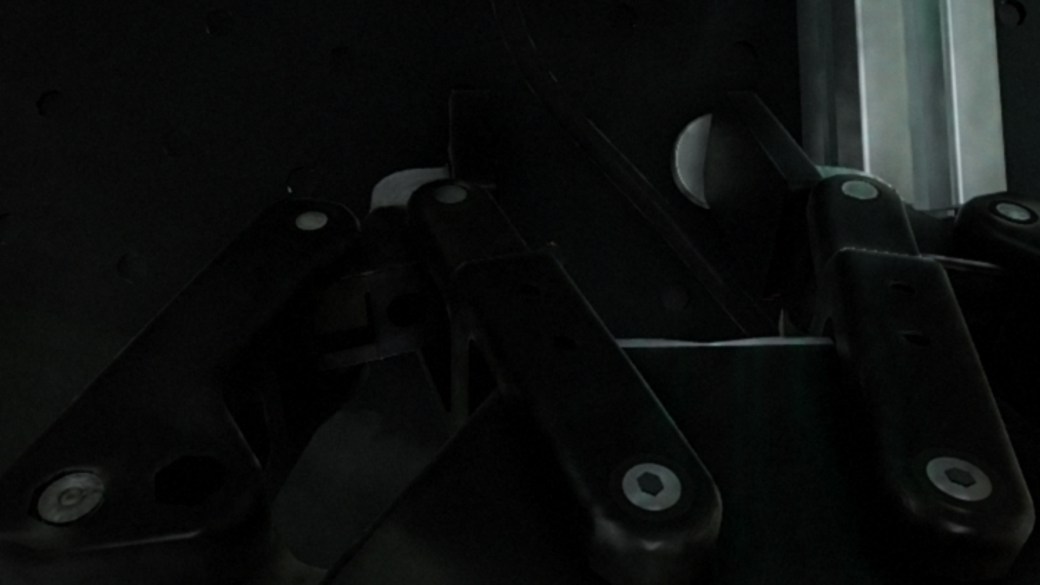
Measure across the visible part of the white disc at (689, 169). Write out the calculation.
Physical size ~ 1.5 cm
Opposite edges: (689, 198), (691, 121)
Size in pixels = sqrt((691 - 689)**2 + (198 - 121)**2) = 77 px
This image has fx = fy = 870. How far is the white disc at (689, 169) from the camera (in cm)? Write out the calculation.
Distance = focal length * physical size / size in pixels = 870 * 1.5 / 77 = 16.9 cm
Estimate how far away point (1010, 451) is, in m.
0.074
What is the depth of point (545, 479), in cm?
7.9
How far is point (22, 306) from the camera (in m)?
0.177
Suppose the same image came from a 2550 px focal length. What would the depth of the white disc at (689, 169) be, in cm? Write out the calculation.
Distance = focal length * physical size / size in pixels = 2550 * 1.5 / 77 = 49.7 cm
